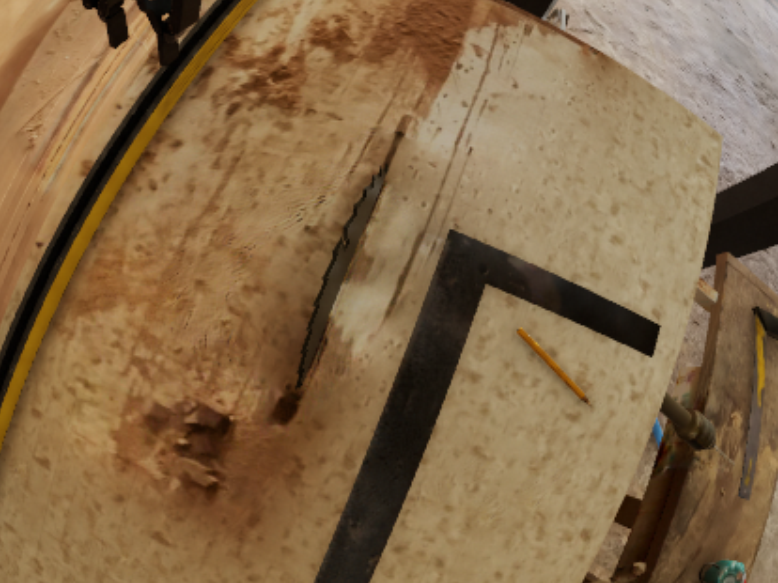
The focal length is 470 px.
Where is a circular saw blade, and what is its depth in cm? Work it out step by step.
Pixel: (324, 305)
Edges: (298, 364), (374, 175)
Size in the image = sqrt((374 - 298)**2 + (364 - 175)**2) = 204 px
Physical size ~ 18.5 cm
Distance = focal length * physical size / size in the image = 470 * 18.5 / 204 = 42.6 cm
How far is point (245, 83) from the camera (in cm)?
46.3
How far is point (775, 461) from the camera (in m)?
0.591
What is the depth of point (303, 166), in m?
0.459
